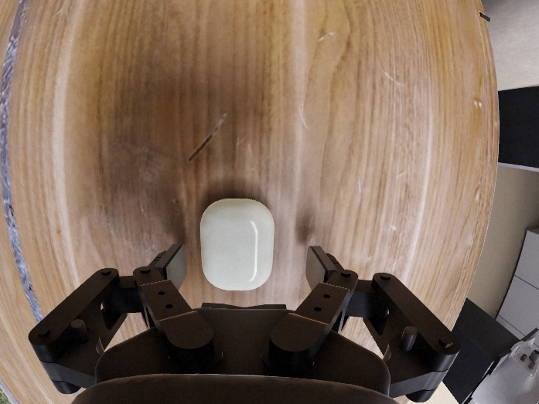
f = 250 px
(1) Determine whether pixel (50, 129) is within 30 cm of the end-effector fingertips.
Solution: Yes.
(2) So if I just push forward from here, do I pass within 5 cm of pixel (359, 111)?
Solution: No.
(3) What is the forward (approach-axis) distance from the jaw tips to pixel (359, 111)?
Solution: ~1.5 cm.
